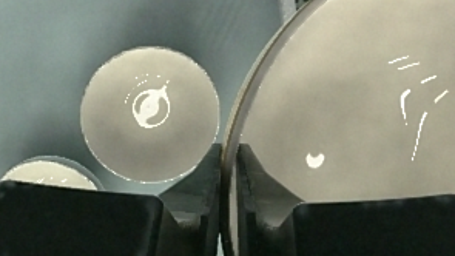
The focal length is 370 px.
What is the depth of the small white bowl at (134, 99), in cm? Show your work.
Real span ≈ 12.1 cm
Opposite edges: (80, 114), (220, 114)
Span in the image = 220 - 80 = 140 px
Depth = focal length × real span / span in the image = 370 × 12.1 / 140 = 32.0 cm
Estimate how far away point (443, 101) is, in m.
0.197
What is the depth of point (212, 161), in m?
0.118
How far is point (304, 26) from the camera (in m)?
0.155
